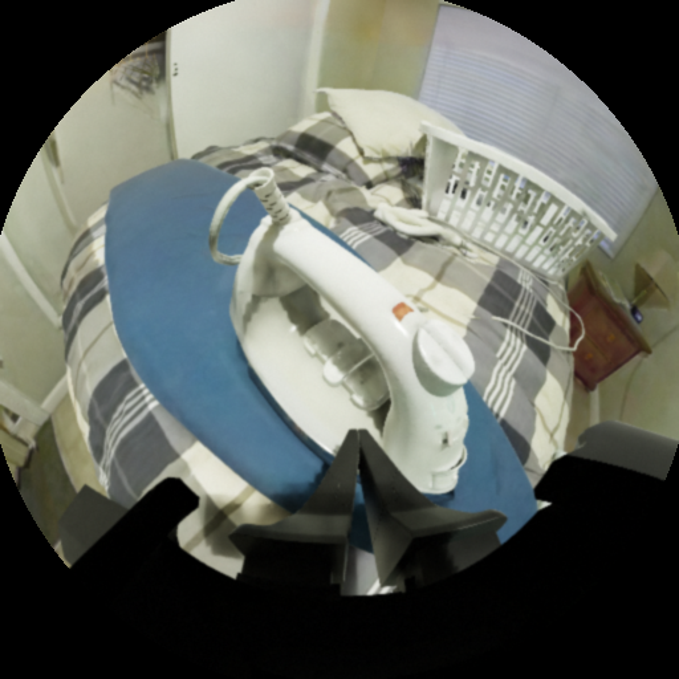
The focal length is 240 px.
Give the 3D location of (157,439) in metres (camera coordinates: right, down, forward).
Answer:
(-0.179, 0.098, 0.179)

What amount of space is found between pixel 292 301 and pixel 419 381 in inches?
4.68

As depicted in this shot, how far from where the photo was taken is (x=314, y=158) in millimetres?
612

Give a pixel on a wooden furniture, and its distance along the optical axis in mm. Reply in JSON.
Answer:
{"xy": [594, 321], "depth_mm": 890}

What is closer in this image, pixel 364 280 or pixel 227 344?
pixel 364 280

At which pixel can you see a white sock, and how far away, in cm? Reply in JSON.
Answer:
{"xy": [411, 230], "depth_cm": 42.5}

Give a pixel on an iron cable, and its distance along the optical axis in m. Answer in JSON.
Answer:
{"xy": [272, 199], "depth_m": 0.110}

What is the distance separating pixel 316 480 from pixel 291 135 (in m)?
0.909

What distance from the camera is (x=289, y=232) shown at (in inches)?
5.23

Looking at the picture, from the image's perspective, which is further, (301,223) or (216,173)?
(216,173)

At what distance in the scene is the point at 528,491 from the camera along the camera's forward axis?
6.63 inches

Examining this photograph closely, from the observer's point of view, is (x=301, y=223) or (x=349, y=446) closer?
(x=349, y=446)

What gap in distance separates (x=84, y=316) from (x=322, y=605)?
478mm

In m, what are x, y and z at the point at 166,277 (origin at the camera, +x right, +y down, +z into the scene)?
(-0.231, -0.082, 0.262)

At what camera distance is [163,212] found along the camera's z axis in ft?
1.170

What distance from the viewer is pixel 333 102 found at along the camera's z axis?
56.0cm

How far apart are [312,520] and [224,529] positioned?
168 millimetres

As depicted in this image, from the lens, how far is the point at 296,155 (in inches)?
25.13

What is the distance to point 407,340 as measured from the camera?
103mm

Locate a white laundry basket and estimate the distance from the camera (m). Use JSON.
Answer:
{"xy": [476, 220], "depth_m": 0.462}

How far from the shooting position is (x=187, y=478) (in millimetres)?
168
